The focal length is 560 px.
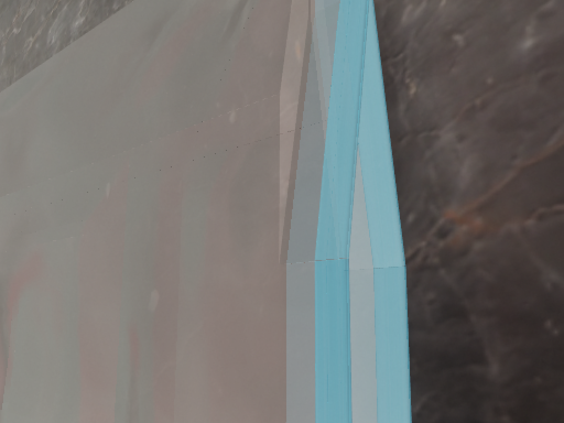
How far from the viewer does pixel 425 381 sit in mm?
126

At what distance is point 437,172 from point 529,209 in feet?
0.076

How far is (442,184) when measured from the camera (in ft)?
0.428

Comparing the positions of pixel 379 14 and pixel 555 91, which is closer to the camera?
pixel 555 91

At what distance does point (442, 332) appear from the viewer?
0.411 ft

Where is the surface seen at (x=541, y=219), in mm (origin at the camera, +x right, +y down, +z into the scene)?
(52, 2, 114)

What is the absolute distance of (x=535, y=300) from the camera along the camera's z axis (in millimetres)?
113

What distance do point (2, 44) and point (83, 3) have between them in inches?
4.18

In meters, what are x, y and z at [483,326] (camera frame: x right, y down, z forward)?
(0.042, 0.024, 0.119)

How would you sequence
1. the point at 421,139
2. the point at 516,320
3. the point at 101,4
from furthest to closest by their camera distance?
the point at 101,4
the point at 421,139
the point at 516,320

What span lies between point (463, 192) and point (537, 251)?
2.1 centimetres

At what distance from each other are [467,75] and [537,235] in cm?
4.0

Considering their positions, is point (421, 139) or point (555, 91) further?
point (421, 139)

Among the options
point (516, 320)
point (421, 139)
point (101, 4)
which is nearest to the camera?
point (516, 320)

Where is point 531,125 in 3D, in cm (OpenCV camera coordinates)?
(5.2, -1.8, 11.8)

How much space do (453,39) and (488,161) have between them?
0.105 feet

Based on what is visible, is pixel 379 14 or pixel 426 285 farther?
pixel 379 14

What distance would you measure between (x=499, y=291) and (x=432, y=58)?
5.8cm

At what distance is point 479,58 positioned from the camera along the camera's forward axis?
128 mm

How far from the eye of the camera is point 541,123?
0.117m

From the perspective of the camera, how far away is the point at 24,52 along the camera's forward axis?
0.326 meters

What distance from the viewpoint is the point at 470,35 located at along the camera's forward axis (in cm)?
13.1

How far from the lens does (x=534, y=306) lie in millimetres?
113
